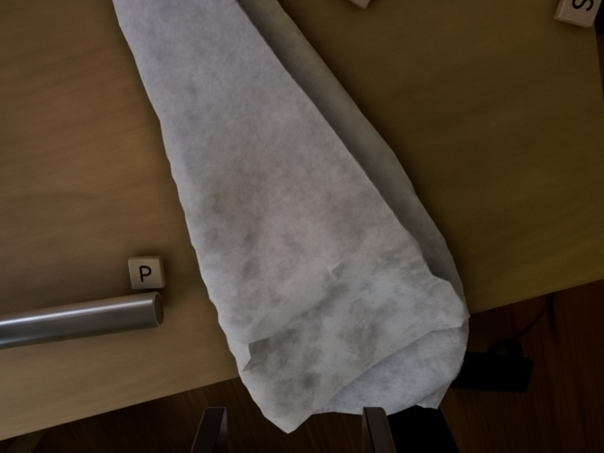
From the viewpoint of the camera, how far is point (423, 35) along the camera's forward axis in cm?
25.9

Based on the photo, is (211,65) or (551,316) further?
(551,316)

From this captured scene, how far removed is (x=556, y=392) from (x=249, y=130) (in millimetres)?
1233

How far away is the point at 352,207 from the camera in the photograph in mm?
244

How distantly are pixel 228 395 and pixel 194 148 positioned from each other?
3.422 ft

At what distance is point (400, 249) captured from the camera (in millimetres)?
246

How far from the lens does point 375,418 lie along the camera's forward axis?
0.481ft

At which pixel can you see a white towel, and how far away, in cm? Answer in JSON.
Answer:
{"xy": [289, 252], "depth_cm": 25.3}

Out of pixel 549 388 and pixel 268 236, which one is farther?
pixel 549 388

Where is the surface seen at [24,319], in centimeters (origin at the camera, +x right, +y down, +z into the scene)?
(-15.9, 5.3, 27.7)

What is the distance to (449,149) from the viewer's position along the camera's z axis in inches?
10.87

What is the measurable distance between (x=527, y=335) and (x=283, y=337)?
40.50 inches

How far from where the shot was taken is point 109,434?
120.4cm

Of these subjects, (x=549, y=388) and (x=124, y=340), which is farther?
(x=549, y=388)

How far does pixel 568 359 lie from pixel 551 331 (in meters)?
0.09

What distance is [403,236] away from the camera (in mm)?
243

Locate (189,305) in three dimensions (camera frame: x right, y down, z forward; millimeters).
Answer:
(-70, 49, 301)

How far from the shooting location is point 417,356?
305 millimetres

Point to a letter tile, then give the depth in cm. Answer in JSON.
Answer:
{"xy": [143, 266], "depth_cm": 28.7}
